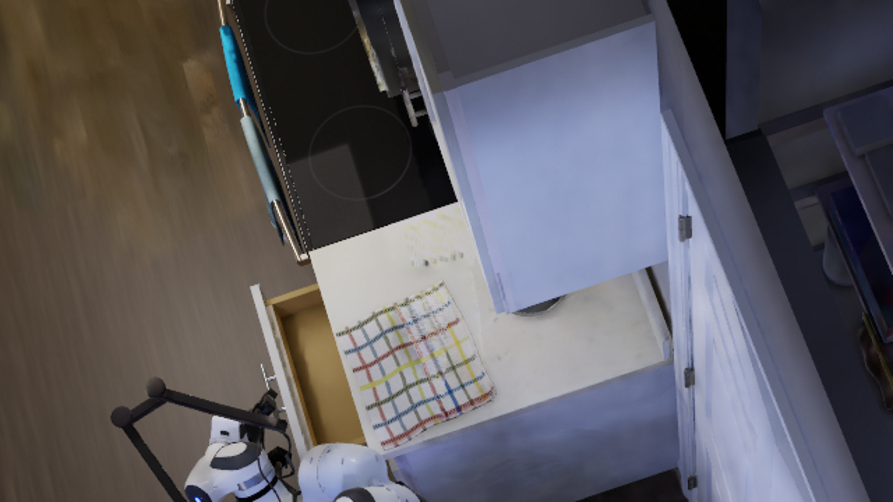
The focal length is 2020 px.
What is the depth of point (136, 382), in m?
5.231
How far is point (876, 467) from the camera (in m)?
2.807
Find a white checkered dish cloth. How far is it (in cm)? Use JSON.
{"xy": [441, 361], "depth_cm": 417.6}
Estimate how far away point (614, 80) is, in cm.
298.0
